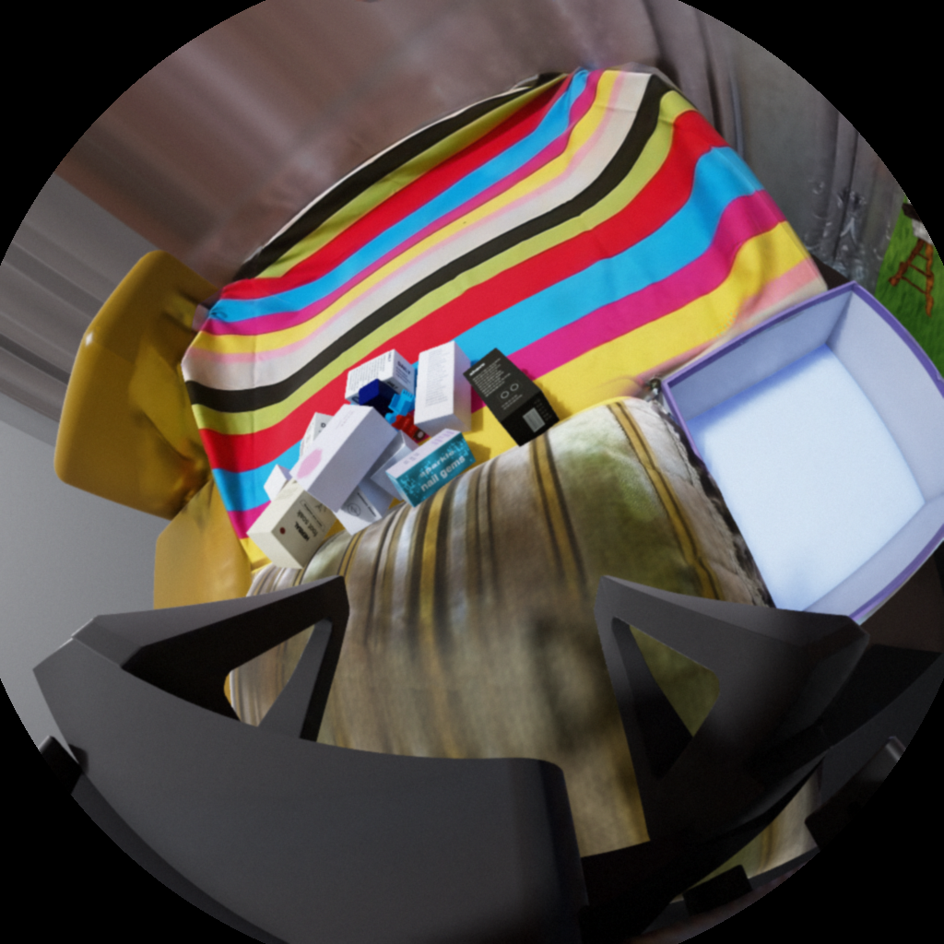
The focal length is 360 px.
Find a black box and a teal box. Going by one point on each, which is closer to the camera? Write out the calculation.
Black box: at (515, 403), depth ≈ 25.3 cm
Teal box: at (427, 478), depth ≈ 28.4 cm
Comparison: 25.3 < 28.4
Closer: black box
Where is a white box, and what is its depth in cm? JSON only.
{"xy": [348, 454], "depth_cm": 27.1}
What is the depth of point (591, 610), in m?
0.153
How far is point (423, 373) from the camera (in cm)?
33.4
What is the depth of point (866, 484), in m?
0.216
